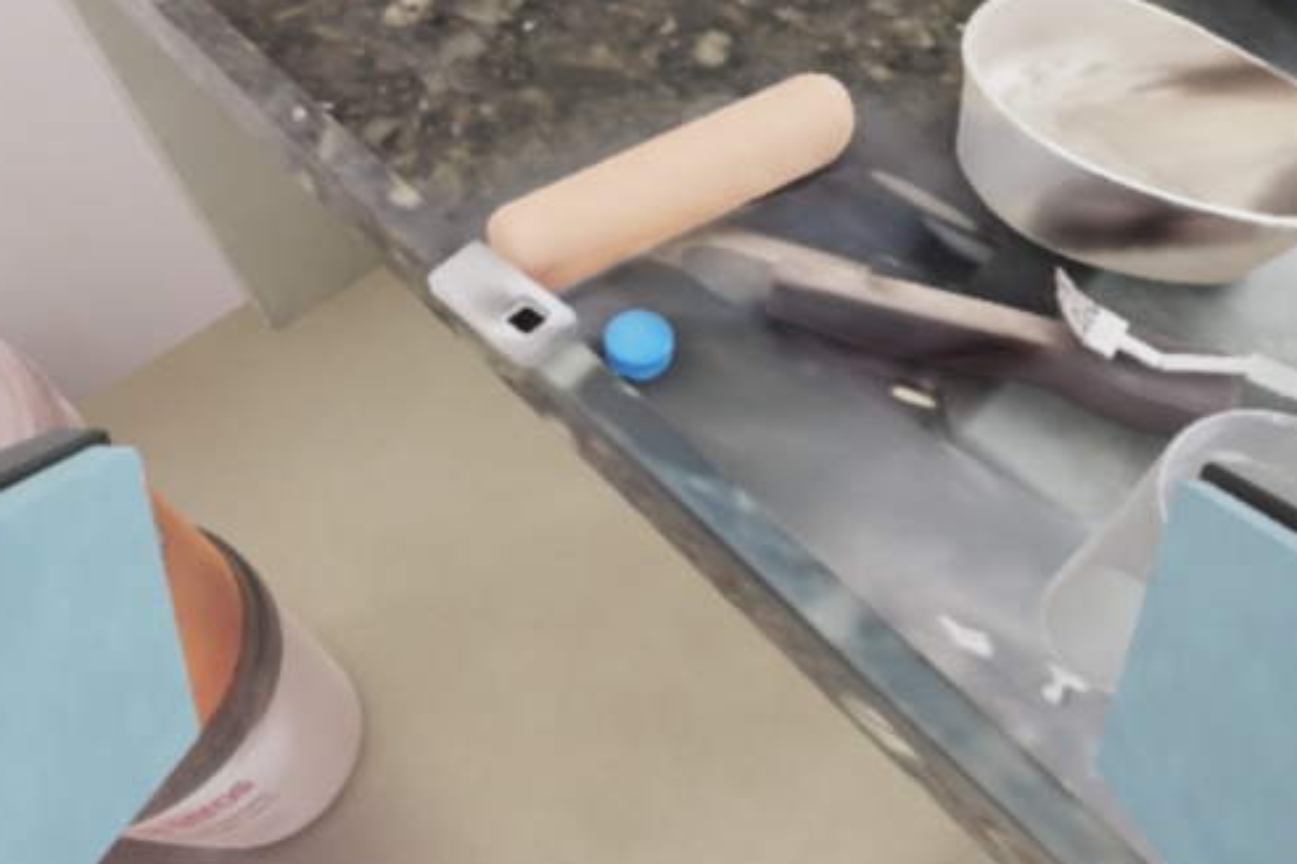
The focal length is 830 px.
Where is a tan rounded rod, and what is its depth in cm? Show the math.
Pixel: (812, 112)
Opposite edges: (654, 140), (695, 226)
Apparent size = √((695 − 654)² + (226 − 140)²) = 95 px
True size ≈ 4.1 cm
Depth = focal length × true size / apparent size = 830 × 4.1 / 95 = 35.8 cm
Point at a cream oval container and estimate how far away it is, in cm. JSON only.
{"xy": [1153, 104], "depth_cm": 40.5}
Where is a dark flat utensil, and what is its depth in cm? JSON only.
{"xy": [1094, 379], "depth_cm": 33.9}
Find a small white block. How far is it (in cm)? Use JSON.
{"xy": [482, 270], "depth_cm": 34.9}
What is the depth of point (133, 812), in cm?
6.8
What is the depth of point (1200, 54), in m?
0.380
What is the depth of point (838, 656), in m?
0.289
